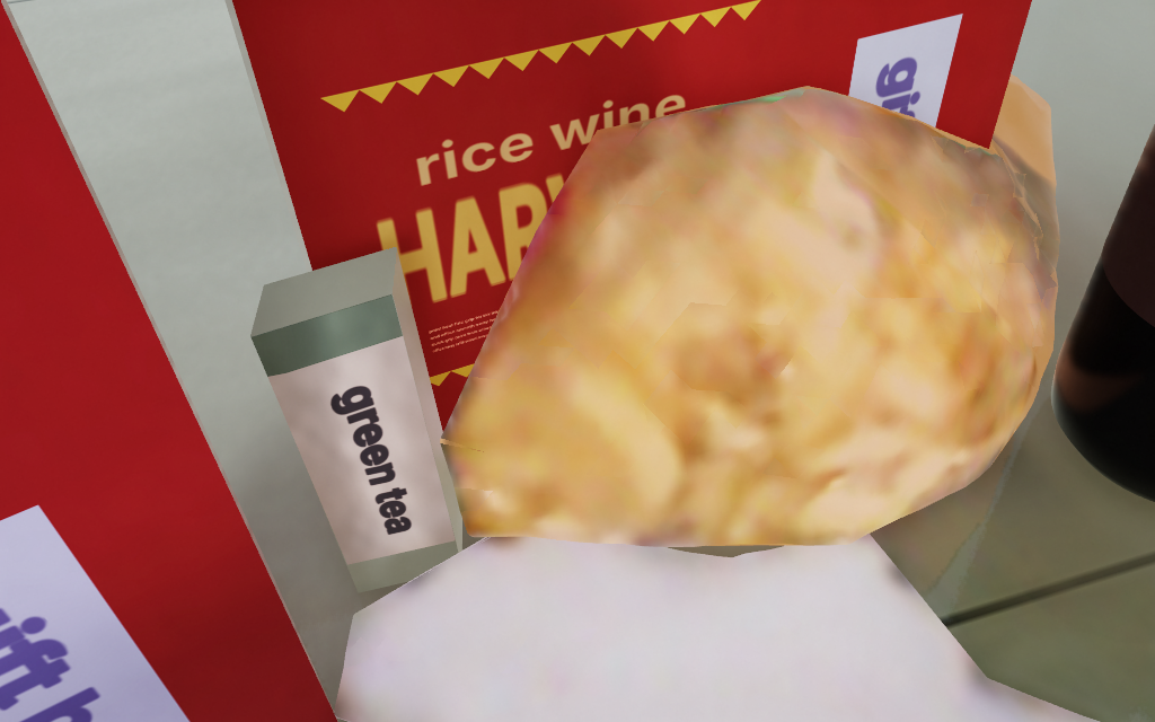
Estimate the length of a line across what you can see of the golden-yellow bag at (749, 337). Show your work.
Real size ≈ 16.0 cm
Edges: (735, 101), (762, 544)
Apparent size = sqrt((762 - 735)^2 + (544 - 101)^2) = 444 px
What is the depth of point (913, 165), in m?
0.36
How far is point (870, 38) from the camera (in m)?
0.36
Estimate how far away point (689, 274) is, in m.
0.29
